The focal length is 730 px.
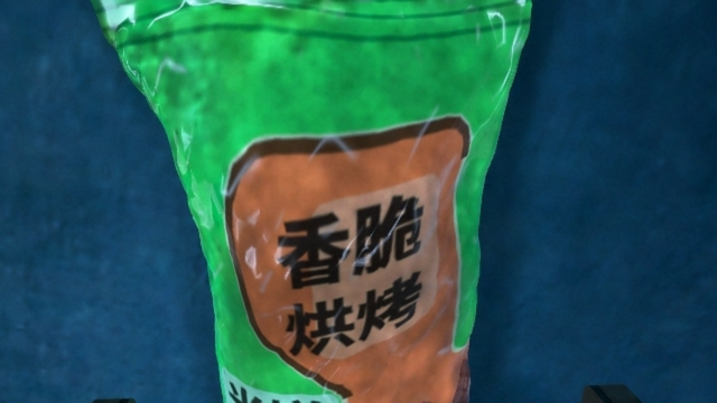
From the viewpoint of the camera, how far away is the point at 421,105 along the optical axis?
162mm

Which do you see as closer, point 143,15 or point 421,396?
point 143,15

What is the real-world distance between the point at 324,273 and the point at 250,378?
1.54 inches

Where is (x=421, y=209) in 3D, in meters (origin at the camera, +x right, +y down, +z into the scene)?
(0.014, 0.002, 0.159)

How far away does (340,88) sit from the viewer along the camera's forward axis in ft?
0.532

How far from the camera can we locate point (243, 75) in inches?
6.45

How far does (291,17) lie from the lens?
16.6 centimetres

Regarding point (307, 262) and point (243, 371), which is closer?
point (307, 262)

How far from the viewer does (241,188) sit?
158 millimetres

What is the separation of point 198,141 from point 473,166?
0.063m

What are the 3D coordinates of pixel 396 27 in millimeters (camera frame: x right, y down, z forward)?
(9, -40, 166)

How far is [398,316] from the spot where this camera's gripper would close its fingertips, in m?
0.028

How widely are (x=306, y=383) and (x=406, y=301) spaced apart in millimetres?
30

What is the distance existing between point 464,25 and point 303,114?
0.137 feet

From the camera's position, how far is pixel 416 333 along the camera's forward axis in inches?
6.88

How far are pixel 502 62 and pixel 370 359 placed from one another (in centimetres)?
7.5

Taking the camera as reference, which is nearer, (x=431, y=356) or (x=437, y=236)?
(x=437, y=236)

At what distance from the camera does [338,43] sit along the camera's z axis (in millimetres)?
165

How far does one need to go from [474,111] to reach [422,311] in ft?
0.159

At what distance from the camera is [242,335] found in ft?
0.557

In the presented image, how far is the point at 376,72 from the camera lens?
163mm

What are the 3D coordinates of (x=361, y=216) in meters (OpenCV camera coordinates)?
(0.001, 0.003, 0.156)

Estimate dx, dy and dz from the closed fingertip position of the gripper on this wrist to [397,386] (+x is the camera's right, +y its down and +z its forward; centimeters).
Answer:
(0.9, 0.1, 3.5)

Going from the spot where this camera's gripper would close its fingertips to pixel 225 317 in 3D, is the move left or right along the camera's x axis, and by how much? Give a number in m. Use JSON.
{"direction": "left", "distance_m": 0.032}
